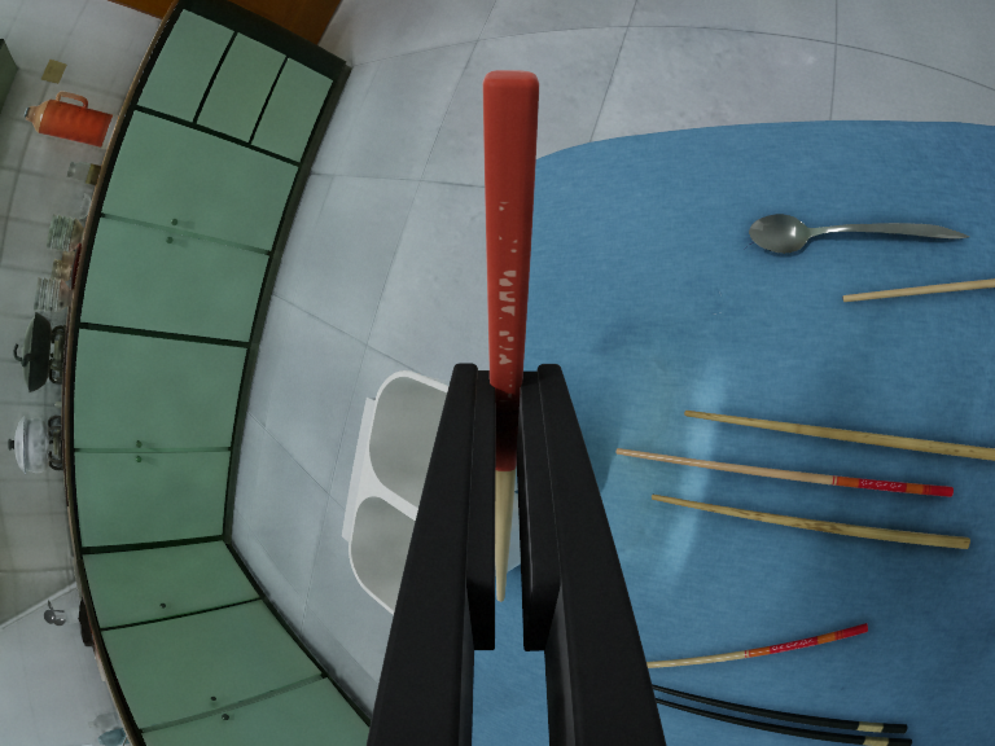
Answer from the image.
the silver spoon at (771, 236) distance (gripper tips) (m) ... 0.255
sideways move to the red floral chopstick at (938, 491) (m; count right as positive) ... 0.258
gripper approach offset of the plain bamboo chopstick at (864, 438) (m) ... 0.081
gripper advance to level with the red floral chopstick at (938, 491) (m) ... 0.036
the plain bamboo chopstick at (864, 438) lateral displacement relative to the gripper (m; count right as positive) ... 0.213
